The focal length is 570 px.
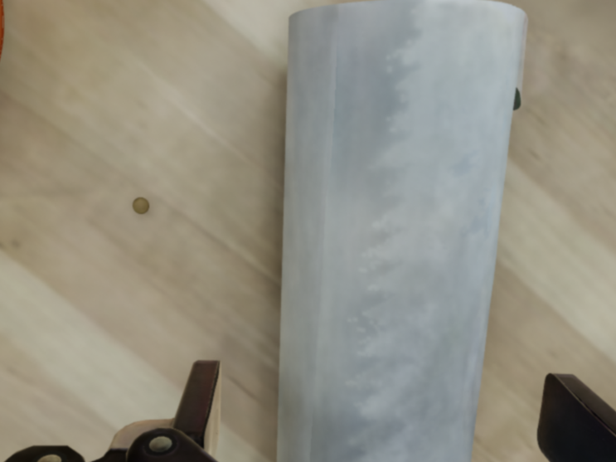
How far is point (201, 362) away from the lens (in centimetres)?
14.3

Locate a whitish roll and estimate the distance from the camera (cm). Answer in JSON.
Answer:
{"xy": [417, 172], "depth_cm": 13.1}

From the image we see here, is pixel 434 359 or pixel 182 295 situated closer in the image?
pixel 434 359

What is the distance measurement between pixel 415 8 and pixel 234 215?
0.292ft

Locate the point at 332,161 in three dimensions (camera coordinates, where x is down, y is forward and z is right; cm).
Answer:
(-1.7, 13.8, 0.6)

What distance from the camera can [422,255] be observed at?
0.134 m

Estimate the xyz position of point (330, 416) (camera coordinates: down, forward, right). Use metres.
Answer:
(0.047, 0.146, 0.006)

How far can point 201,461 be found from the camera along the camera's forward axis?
99mm

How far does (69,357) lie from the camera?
0.193 metres

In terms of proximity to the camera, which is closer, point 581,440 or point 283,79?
point 581,440

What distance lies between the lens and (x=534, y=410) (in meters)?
0.203

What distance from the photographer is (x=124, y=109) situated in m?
0.179

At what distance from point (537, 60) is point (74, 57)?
145 millimetres

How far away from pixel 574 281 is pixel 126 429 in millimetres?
151

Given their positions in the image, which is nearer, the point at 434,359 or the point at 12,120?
the point at 434,359

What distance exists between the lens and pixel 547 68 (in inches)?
7.19

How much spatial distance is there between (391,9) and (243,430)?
0.478 ft

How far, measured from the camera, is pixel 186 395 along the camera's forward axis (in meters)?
0.127
